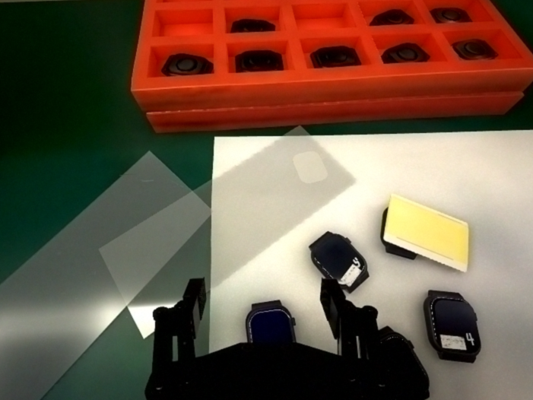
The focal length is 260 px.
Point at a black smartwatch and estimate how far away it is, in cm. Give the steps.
Location: (448, 310)
Opposite edges: (426, 330), (476, 322)
Span in pixels = √((476 - 426)² + (330 - 322)²) = 51 px
True span ≈ 4.3 cm
Distance = focal length · true span / span in pixels = 260 · 4.3 / 51 = 21.9 cm
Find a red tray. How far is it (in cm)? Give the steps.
Location: (489, 104)
Opposite edges: (150, 122), (517, 102)
Span in pixels = √((517 - 150)² + (122 - 102)²) = 368 px
True span ≈ 45.2 cm
Distance = focal length · true span / span in pixels = 260 · 45.2 / 368 = 31.9 cm
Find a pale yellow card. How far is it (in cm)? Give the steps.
Location: (436, 243)
Opposite edges: (387, 216), (468, 248)
Span in pixels = √((468 - 387)² + (248 - 216)²) = 87 px
True span ≈ 8.5 cm
Distance = focal length · true span / span in pixels = 260 · 8.5 / 87 = 25.4 cm
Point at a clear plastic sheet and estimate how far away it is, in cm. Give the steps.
Location: (237, 212)
Opposite edges: (120, 294), (321, 145)
Span in pixels = √((321 - 120)² + (294 - 145)²) = 250 px
True span ≈ 26.9 cm
Distance = focal length · true span / span in pixels = 260 · 26.9 / 250 = 28.0 cm
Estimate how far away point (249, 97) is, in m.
0.295
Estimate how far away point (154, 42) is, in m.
0.307
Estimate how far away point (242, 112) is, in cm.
31.1
